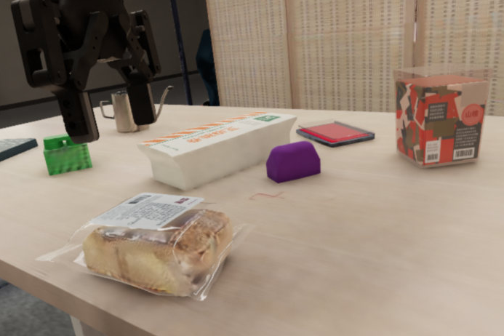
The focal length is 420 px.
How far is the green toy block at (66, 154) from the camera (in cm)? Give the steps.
Physical size: about 5.8 cm
Edges: (62, 133), (70, 171)
Size in pixels = sqrt((70 - 62)^2 + (171 - 133)^2) = 39 px
Depth = focal length * physical size / size in pixels = 420 * 5.8 / 39 = 62.5 cm
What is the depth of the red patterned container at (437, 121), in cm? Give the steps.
Physical size: about 12.9 cm
Edges: (442, 64), (447, 165)
Size in pixels = sqrt((447 - 442)^2 + (165 - 64)^2) = 101 px
Depth = focal length * physical size / size in pixels = 420 * 12.9 / 101 = 53.6 cm
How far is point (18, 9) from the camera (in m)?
0.284
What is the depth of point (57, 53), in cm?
29.0
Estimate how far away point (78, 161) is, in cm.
64.4
